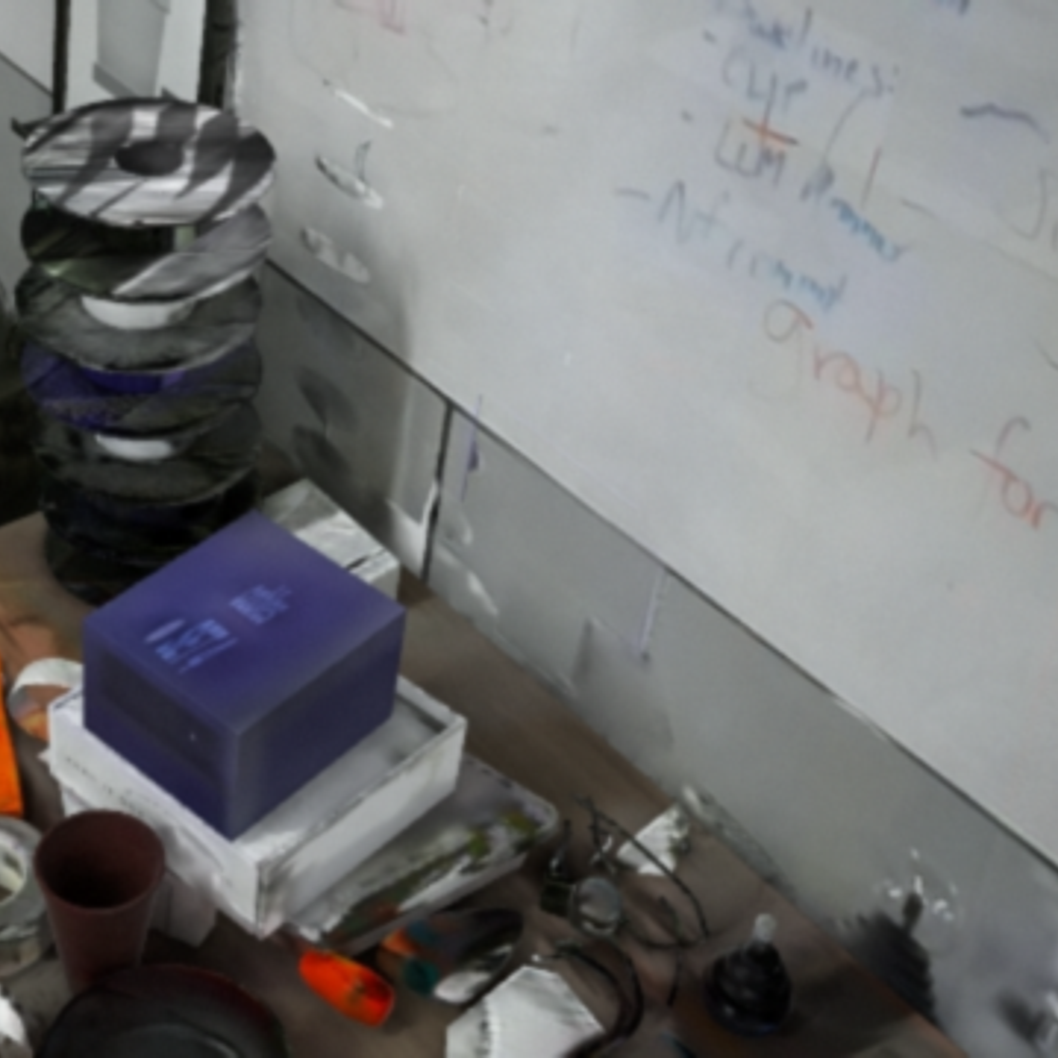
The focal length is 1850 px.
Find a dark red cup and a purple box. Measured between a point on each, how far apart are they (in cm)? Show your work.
Dark red cup: pixel (83, 862), depth ≈ 131.6 cm
Purple box: pixel (174, 686), depth ≈ 122.8 cm
Gap across the image ≈ 14.9 cm
Depth gap = 131.6 − 122.8 = 8.8 cm
Distance = √(gap across the image² + depth gap²) = √(14.9² + 8.8²) = 17.3 cm
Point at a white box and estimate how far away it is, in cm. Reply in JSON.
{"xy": [263, 862], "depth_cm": 125.5}
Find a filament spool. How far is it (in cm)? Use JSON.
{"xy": [98, 227], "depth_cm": 147.3}
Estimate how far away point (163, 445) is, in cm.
158.6
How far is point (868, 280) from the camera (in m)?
1.178
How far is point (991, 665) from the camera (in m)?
1.209
